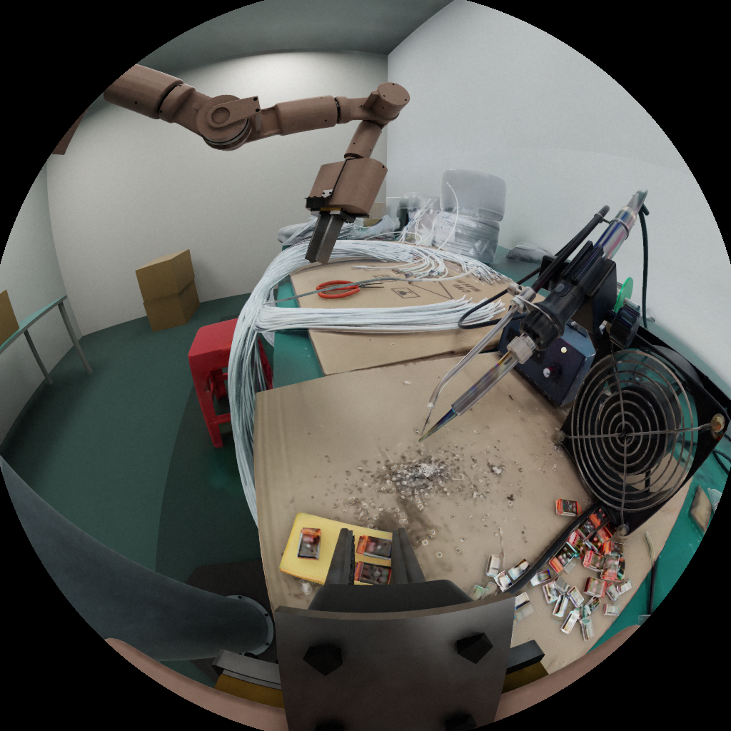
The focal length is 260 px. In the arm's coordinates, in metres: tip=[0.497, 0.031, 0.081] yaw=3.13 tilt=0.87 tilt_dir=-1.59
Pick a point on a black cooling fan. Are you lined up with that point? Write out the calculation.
Black cooling fan: pixel (617, 449)
Spot straight below the gripper: (372, 551)
Offset right in the image ≈ 0.180 m
Offset up in the image ≈ 0.026 m
Image right, in the arm's axes = (cos(yaw), sin(yaw)) = (cos(3.13), sin(3.13)) = (-1.000, 0.012)
Image up, in the arm's axes = (-sin(yaw), cos(yaw)) = (-0.012, -1.000)
Move = offset right × image right + offset up × image up = 0.180 × (-1.000, 0.012) + 0.026 × (-0.012, -1.000) = (-0.180, -0.024) m
Goal = tip + move = (0.497, 0.031) + (-0.180, -0.024) = (0.317, 0.007) m
Length of the move = √((-0.180)² + (-0.024)²) = 0.182 m
Lined up (within 0.02 m)? 0.182 ≥ 0.02, so no
